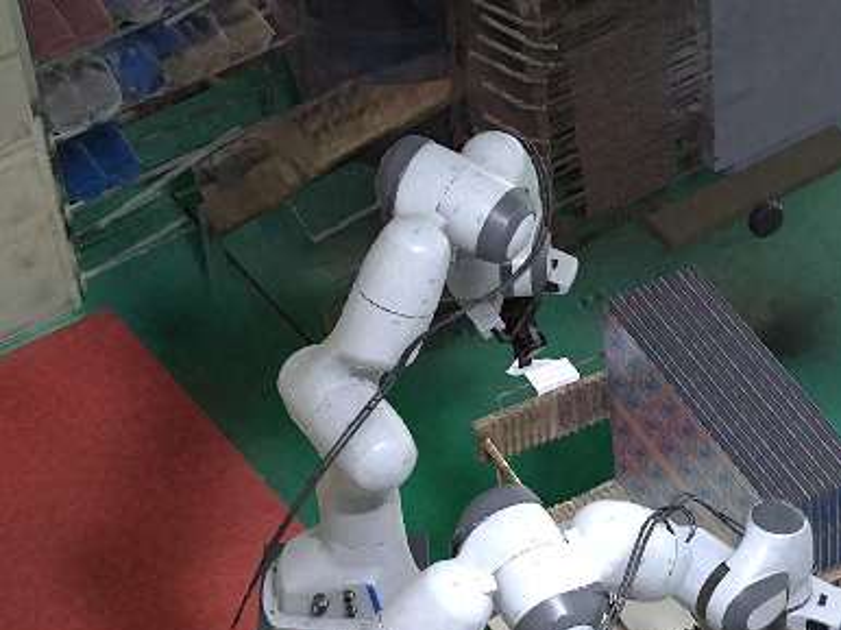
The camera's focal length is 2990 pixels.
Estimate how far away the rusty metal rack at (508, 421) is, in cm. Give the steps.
Real size ≈ 22.6 cm
Edges: (479, 464), (599, 370)
Apparent size = √((599 − 479)² + (464 − 370)²) = 152 px
Distance = focal length × real size ÷ apparent size = 2990 × 22.6 ÷ 152 = 444.6 cm
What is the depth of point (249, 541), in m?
5.651
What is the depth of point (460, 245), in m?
3.856
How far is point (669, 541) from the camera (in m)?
3.503
